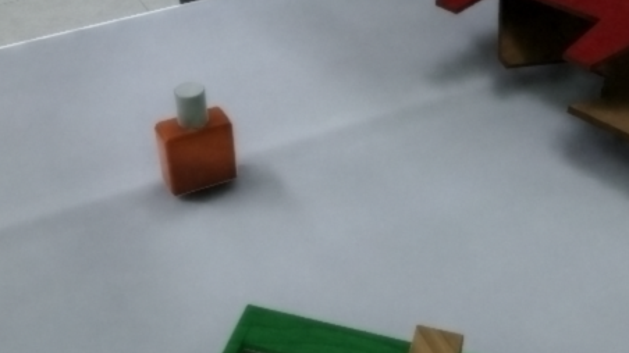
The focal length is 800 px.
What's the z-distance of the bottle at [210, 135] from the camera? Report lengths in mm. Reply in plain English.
The bottle at [210, 135] lies at roughly 258 millimetres from the camera.
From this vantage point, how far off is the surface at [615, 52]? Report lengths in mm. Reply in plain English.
As far as I can tell, the surface at [615, 52] is 277 millimetres from the camera.
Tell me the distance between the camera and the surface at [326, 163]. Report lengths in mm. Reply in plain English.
In this image, the depth of the surface at [326, 163] is roughly 282 millimetres.
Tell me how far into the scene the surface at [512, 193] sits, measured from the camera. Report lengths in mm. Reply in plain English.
The surface at [512, 193] is at a depth of 266 millimetres.
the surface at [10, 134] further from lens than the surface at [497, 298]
Yes.
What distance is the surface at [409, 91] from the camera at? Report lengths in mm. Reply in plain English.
The surface at [409, 91] sits 319 millimetres from the camera.
